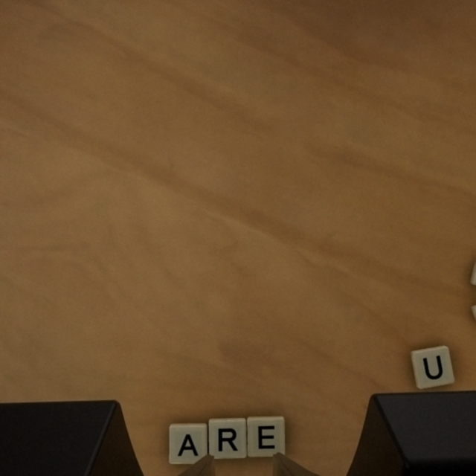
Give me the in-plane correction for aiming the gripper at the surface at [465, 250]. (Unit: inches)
right by 4.7 and up by 1.0
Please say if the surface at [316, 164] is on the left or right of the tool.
right
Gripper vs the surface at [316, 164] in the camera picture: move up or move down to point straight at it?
up
